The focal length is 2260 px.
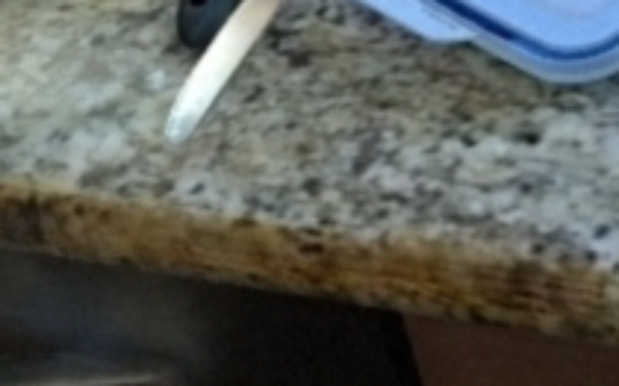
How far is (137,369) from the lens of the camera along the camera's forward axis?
96.0cm

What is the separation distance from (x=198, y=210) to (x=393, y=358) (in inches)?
4.02

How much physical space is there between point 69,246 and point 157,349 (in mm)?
94

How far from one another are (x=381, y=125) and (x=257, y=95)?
0.060m

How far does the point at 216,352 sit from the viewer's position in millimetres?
946

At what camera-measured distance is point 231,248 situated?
84.8 cm

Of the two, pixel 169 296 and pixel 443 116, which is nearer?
pixel 443 116

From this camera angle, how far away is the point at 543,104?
2.818 feet

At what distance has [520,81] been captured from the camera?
2.863ft

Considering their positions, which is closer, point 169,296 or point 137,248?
point 137,248

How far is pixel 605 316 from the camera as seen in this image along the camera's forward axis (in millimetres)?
781

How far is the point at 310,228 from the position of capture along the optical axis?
838 mm

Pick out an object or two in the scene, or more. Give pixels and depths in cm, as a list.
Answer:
- dinner knife (260, 4): 94.6 cm

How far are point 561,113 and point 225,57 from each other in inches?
5.92

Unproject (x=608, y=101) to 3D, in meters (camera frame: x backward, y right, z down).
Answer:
(-0.851, 0.112, -0.034)

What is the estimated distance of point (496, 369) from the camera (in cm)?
86.8

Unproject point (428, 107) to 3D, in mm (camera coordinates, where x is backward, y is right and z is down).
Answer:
(-874, 46, -33)
